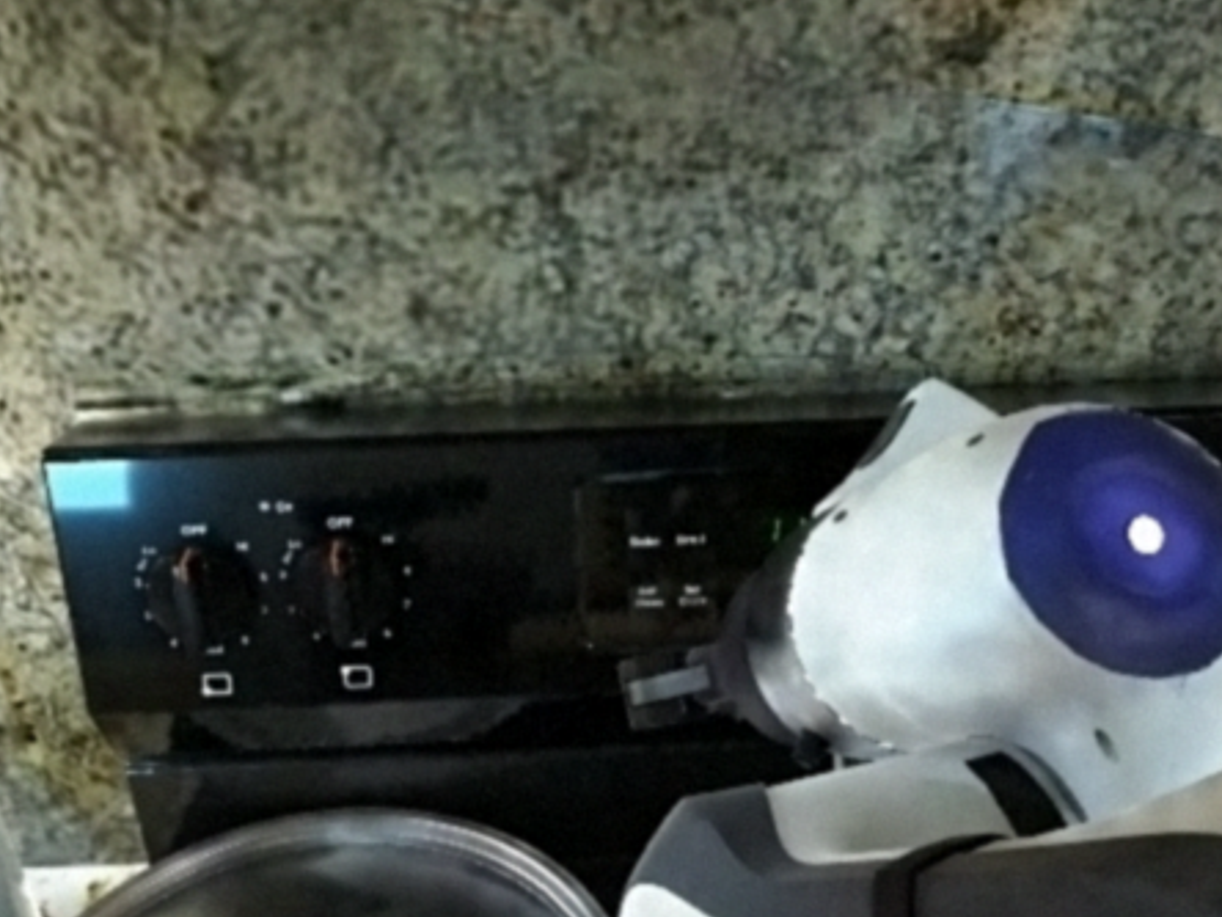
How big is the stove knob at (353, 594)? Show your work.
Actual size ≈ 5.0 cm
Edges: (308, 549), (380, 622)
Size in the image = sqrt((380 - 308)^2 + (622 - 549)^2) = 103 px
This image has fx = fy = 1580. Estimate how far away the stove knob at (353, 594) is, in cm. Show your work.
Distance = focal length * actual size / size in the image = 1580 * 5.0 / 103 = 76.7 cm
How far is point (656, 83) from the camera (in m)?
0.740
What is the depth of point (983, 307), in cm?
81.7
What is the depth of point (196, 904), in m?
0.840
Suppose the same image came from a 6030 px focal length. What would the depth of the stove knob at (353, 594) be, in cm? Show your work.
Distance = focal length * actual size / size in the image = 6030 * 5.0 / 103 = 292.7 cm
